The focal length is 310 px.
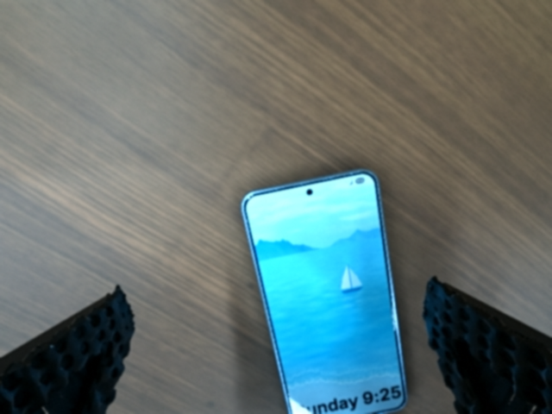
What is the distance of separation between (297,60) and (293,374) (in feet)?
0.556

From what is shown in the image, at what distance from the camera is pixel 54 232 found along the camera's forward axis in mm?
160

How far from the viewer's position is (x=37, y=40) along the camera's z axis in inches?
5.61

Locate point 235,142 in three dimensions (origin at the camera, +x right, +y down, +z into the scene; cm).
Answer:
(-2.0, -3.3, 15.8)

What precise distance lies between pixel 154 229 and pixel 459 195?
0.545 ft

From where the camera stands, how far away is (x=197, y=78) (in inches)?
5.92

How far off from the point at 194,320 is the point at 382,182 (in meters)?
0.129

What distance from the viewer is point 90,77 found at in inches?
5.79

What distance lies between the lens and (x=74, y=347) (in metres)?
0.073

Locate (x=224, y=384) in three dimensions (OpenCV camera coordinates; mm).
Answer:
(-31, 106, 185)

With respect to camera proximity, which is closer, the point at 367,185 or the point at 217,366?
the point at 367,185

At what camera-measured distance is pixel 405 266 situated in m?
0.177

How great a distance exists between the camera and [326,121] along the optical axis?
0.158 meters

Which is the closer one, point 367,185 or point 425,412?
point 367,185

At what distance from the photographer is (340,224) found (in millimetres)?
160

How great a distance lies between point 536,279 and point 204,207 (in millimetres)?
198

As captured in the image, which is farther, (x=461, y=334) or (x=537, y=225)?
(x=537, y=225)
